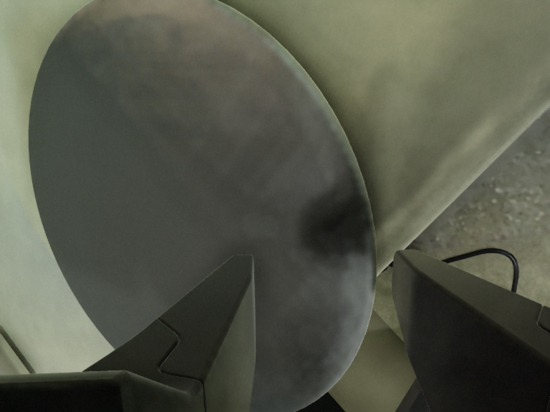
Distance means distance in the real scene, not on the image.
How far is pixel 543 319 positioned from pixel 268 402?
8.3cm

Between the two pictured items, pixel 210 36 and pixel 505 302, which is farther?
pixel 210 36

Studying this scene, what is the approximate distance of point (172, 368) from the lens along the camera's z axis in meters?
0.060

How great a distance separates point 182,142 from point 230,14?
3.2 centimetres

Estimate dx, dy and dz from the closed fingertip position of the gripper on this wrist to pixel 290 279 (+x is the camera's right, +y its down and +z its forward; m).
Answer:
(-0.006, 0.002, 0.009)

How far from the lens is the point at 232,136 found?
0.116m

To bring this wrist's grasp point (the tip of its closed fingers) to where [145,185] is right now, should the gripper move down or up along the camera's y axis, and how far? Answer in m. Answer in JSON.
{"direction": "up", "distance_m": 0.020}

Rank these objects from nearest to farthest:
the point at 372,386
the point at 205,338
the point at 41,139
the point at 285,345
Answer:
the point at 205,338
the point at 285,345
the point at 41,139
the point at 372,386

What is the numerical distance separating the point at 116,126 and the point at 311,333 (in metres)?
0.070

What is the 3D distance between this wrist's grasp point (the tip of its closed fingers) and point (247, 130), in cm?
3.4

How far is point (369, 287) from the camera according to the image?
0.358ft

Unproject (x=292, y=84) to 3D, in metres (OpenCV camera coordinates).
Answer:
(0.003, -0.023, 0.104)

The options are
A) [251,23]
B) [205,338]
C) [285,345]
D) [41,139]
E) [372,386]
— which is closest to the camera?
[205,338]

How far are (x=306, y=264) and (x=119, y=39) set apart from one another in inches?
2.67

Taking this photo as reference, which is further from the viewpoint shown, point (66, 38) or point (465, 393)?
point (66, 38)

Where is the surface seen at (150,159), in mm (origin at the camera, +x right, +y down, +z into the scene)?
(-31, -12, 133)

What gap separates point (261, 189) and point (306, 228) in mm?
13

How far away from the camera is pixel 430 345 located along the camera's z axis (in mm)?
90

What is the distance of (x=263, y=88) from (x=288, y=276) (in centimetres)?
4.1

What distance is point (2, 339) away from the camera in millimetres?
246

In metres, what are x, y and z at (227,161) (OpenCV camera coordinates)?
(-0.011, -0.010, 0.119)

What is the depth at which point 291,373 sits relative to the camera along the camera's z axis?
12.9 cm

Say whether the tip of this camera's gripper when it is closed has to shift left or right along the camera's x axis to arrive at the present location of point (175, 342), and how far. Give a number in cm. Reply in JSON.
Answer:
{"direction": "left", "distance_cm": 2.2}

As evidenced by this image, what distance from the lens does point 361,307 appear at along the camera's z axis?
112 mm

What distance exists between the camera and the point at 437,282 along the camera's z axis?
87mm

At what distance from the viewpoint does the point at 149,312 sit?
0.153m

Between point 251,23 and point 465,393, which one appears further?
point 251,23
